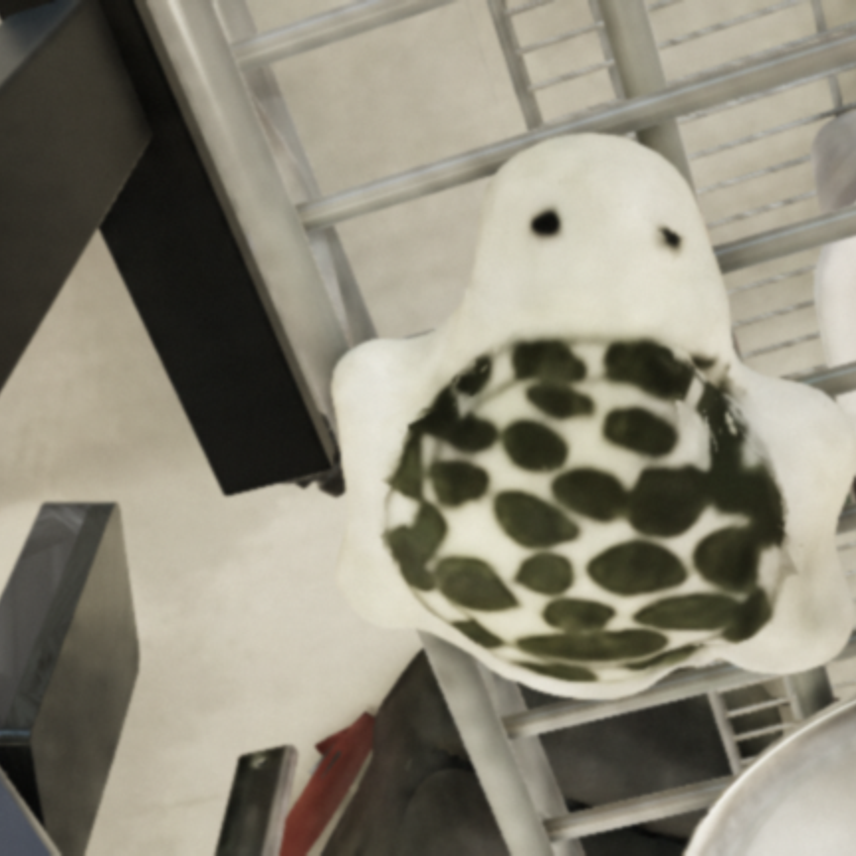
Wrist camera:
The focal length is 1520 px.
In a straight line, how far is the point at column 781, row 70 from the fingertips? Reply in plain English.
The separation between the fingertips and the point at column 781, row 70 measures 5.9 cm.
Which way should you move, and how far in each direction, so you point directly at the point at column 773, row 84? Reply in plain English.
Getting the TCP in line with the point at column 773, row 84 takes 3.0 cm right and 4.4 cm up.
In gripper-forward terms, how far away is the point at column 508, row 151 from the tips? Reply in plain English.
The forward offset of the point at column 508, row 151 from the gripper's fingertips along the gripper's axis is 2.2 cm.
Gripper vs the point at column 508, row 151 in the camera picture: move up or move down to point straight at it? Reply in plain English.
In the gripper's camera frame, the direction toward the point at column 508, row 151 is up.
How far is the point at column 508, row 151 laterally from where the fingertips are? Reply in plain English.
Measured left/right from the fingertips, the point at column 508, row 151 sits 0.1 cm right.
